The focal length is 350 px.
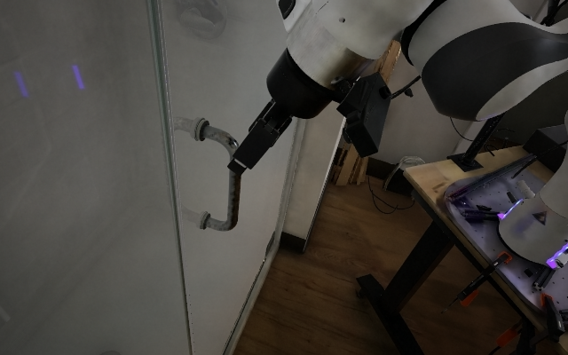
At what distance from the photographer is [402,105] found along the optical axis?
195.4 centimetres

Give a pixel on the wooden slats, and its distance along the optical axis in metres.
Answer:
(351, 159), 2.070 metres

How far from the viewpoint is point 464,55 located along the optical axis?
293 mm

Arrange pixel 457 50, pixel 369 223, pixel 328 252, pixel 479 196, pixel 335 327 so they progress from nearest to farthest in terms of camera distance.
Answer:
1. pixel 457 50
2. pixel 479 196
3. pixel 335 327
4. pixel 328 252
5. pixel 369 223

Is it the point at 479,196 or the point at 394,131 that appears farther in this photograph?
the point at 394,131

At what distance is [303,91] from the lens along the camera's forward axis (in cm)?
36.5

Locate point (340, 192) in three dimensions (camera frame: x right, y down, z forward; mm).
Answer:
(343, 89, 2143)

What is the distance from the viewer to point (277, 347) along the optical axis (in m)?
1.427

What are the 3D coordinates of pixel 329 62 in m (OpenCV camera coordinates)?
(0.043, -0.108, 0.330)

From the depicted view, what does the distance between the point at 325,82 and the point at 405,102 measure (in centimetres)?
174.3

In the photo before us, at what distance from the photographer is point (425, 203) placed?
1.063 metres

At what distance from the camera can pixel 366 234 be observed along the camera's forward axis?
1928 millimetres

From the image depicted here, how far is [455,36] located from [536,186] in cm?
107.6

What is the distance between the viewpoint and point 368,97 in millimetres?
384

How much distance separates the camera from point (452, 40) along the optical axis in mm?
303

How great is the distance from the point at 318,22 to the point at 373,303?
1388 mm

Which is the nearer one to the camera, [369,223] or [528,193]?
[528,193]

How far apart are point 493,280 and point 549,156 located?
0.616m
